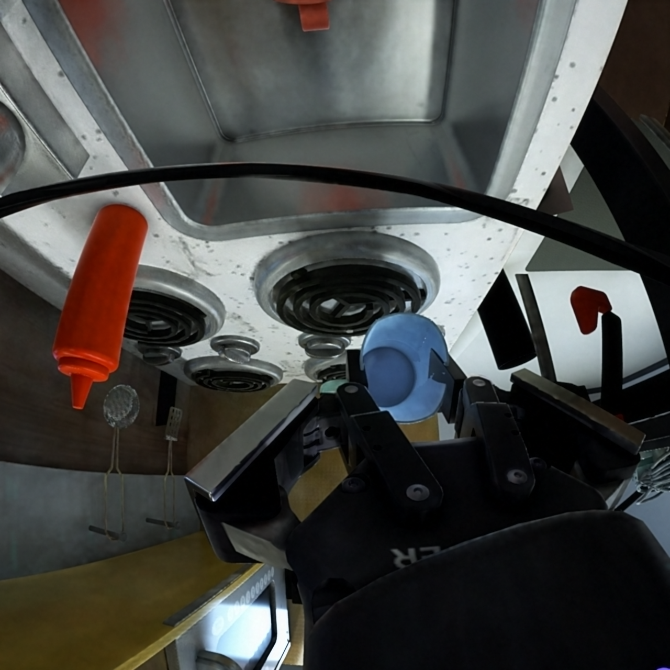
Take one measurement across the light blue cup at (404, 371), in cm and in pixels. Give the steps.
Real size ≈ 4.8 cm
Edge pixels: (404, 312), (404, 423)
Apparent size = 423 - 312 = 111 px
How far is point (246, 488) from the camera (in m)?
0.08
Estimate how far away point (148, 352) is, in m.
0.34
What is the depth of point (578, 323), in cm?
33.8
